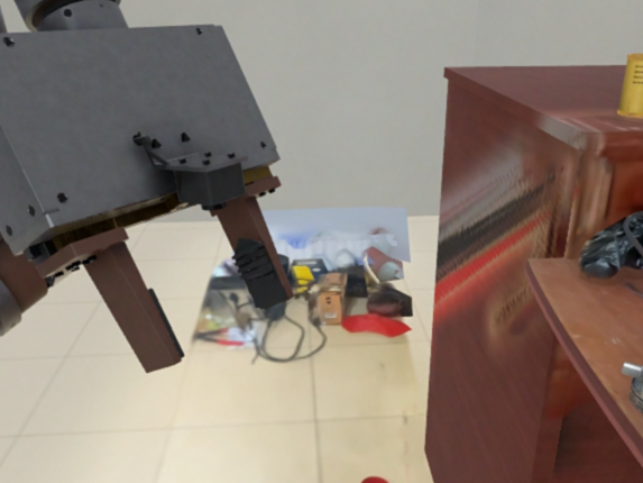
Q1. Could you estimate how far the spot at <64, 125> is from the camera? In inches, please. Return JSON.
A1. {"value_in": 10.7}

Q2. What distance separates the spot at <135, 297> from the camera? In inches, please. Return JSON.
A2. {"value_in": 11.0}

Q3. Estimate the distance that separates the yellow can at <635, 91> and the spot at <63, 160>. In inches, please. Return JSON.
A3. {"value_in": 27.0}

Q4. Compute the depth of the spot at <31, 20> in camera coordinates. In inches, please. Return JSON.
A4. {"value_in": 12.3}

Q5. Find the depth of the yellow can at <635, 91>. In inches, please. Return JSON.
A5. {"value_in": 28.8}

